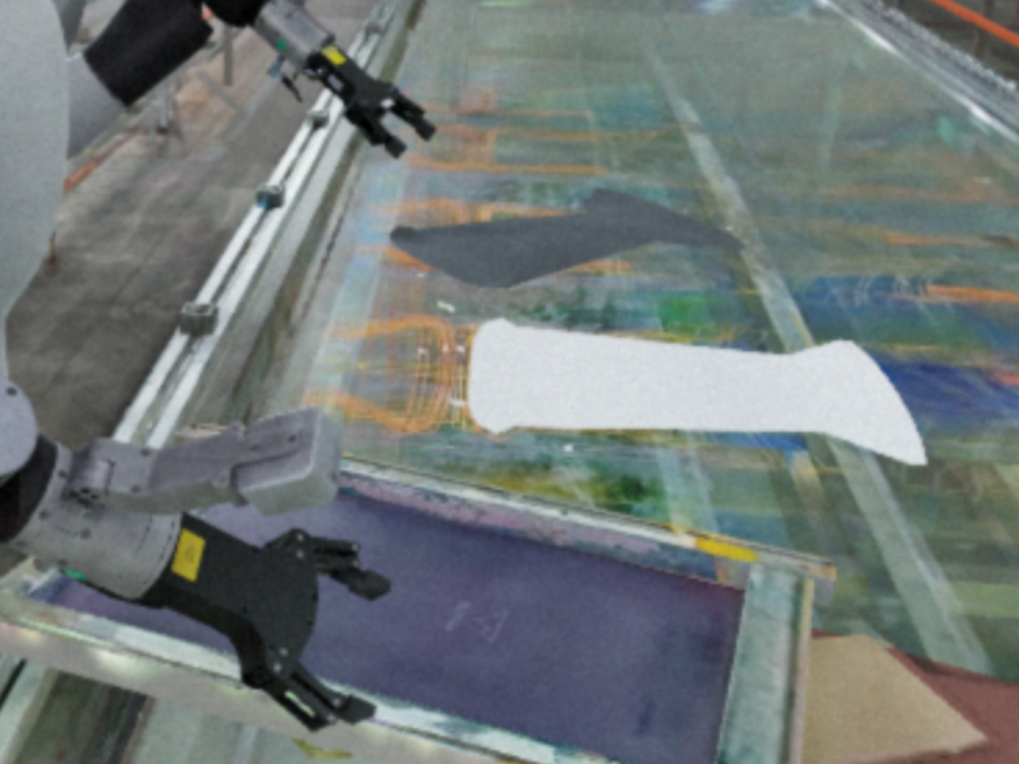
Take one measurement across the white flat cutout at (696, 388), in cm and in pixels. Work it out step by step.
Real span ≈ 46.8 cm
Edges: (471, 372), (904, 404)
Span in the image = √((904 - 471)² + (404 - 372)²) = 434 px
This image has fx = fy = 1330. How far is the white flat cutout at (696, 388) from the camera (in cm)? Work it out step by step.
Distance = focal length × real span / span in the image = 1330 × 46.8 / 434 = 143.4 cm
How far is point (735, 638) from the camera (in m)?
0.994
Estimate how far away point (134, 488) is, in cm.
63.2
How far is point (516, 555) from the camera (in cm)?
109.5
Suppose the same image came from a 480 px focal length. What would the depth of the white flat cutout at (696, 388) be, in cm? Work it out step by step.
Distance = focal length × real span / span in the image = 480 × 46.8 / 434 = 51.8 cm
